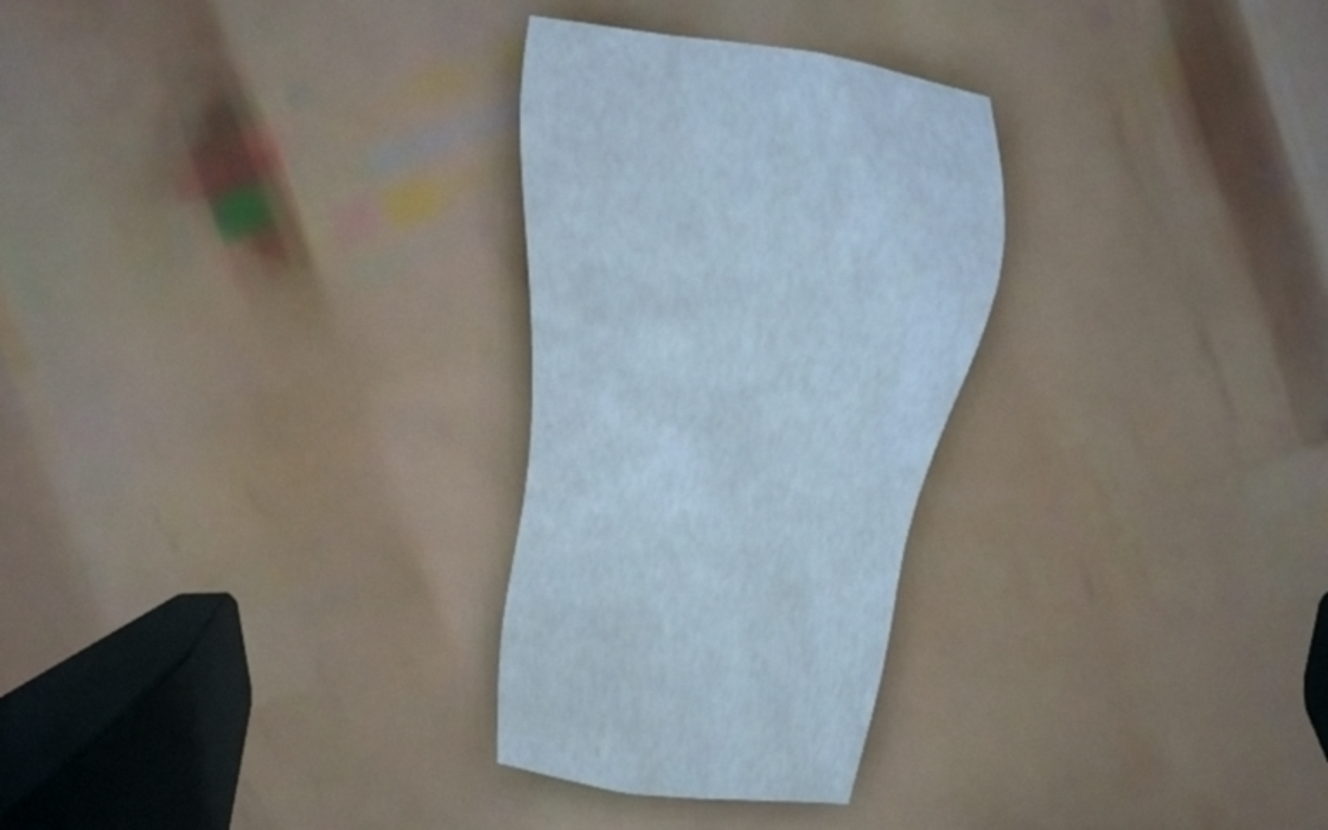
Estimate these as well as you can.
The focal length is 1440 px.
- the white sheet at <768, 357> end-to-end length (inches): 4
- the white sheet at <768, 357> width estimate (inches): 2
